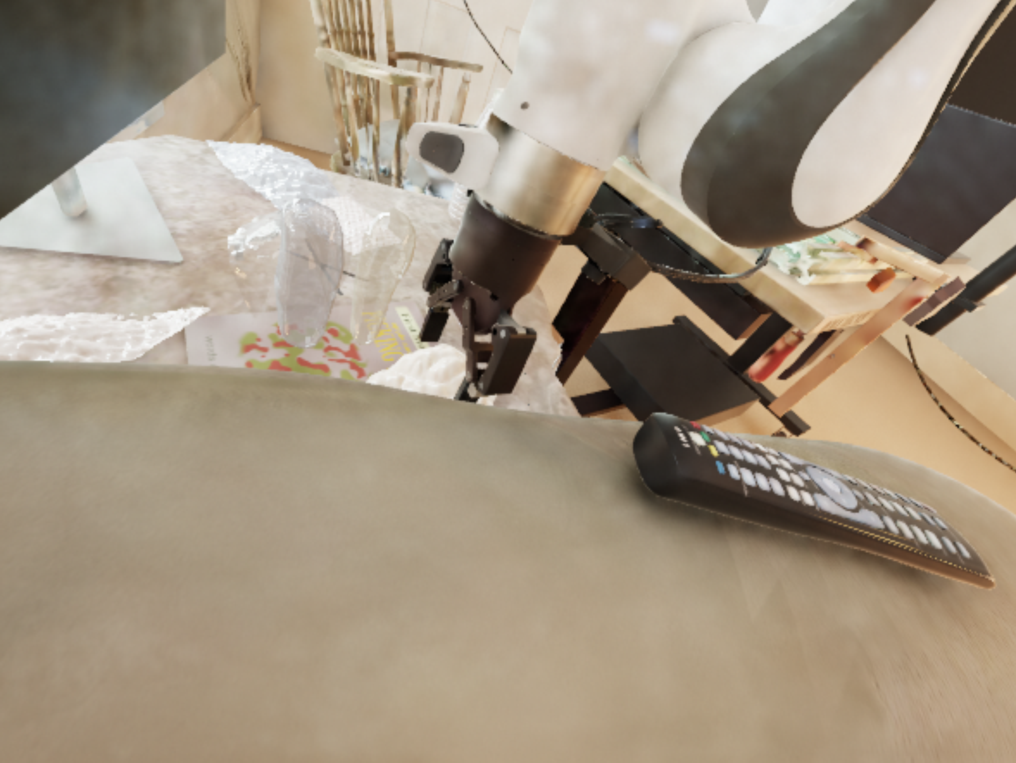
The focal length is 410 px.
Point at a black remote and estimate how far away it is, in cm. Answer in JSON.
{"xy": [777, 477], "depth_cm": 20.1}
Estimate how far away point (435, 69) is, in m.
1.892
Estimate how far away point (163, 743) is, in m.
0.101
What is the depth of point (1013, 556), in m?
0.268
